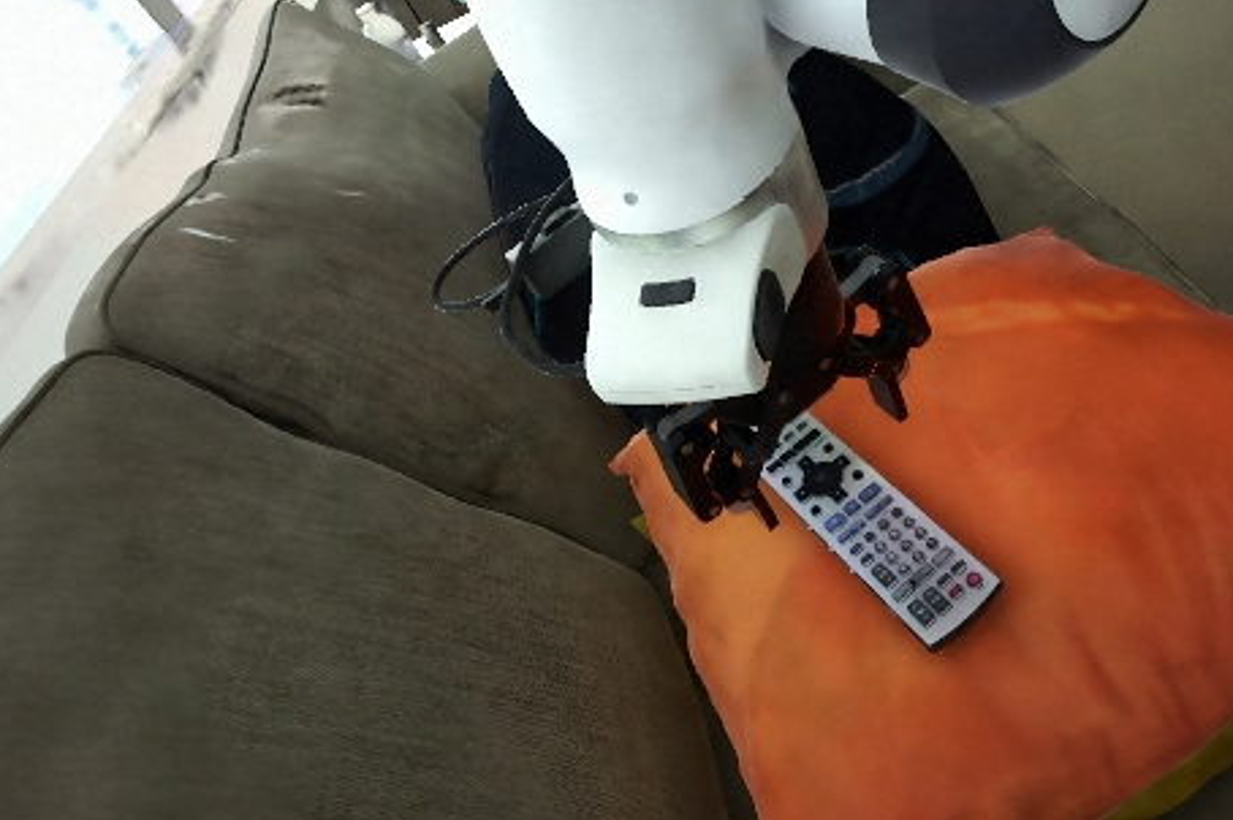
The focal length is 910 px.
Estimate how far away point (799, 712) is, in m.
0.46
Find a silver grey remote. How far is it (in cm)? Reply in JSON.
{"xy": [903, 557], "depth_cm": 48.1}
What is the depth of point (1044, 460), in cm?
50.2
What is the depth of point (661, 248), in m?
0.32
